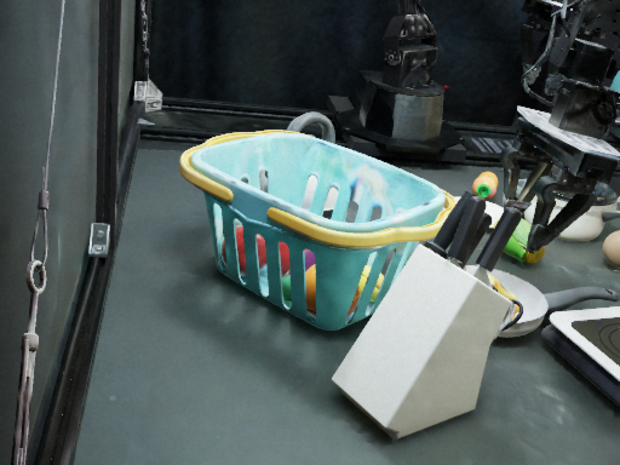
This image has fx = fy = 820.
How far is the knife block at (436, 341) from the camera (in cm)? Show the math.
True size ≈ 14.0 cm
Endpoints: (380, 428), (478, 278)
Apparent size = √((478 - 380)² + (428 - 278)²) = 179 px
Depth = focal length · true size / apparent size = 820 · 14.0 / 179 = 64.1 cm
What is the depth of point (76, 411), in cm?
61.7
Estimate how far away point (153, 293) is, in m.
0.832
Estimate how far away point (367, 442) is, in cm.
65.4
